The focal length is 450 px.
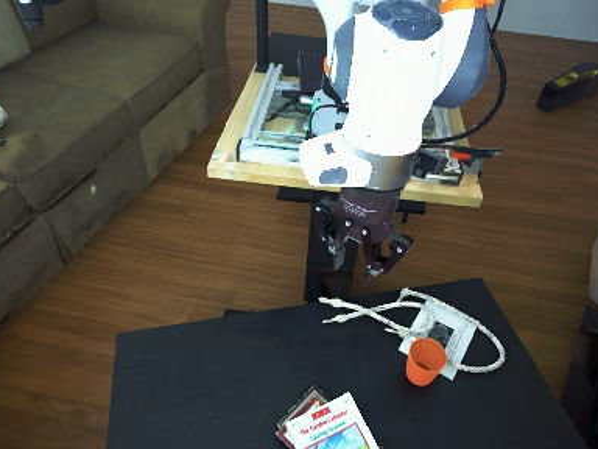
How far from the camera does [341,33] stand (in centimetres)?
49.2

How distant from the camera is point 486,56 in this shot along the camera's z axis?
494 mm

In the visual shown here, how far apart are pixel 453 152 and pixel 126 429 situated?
0.891 meters

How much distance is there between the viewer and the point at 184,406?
0.890 meters

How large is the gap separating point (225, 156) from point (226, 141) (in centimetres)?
6.2

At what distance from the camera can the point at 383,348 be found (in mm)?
996

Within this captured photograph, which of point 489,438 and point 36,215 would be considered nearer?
point 489,438

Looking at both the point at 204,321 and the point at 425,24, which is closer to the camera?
the point at 425,24

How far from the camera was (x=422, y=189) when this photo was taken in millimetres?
974

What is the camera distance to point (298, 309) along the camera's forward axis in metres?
1.063

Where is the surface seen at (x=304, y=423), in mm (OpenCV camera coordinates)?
(11, 370, 834)

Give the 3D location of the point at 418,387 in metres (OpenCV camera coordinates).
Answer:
(0.250, 0.341, 0.933)

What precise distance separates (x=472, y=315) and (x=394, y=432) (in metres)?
0.359

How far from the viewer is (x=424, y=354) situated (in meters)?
0.951

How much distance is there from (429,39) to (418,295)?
31.22 inches

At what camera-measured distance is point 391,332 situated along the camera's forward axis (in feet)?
3.366
